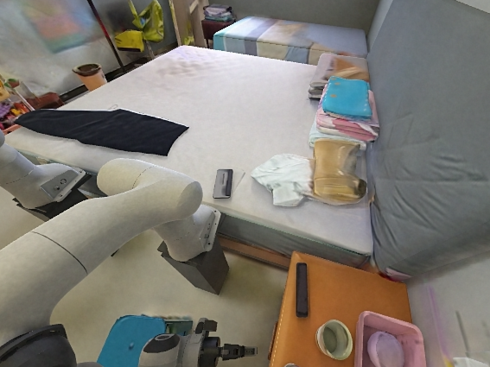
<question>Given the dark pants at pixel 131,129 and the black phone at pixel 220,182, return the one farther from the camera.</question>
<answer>dark pants</answer>
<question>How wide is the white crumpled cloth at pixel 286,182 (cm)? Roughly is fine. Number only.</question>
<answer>29</answer>
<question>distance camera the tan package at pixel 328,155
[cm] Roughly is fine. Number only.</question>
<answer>96</answer>
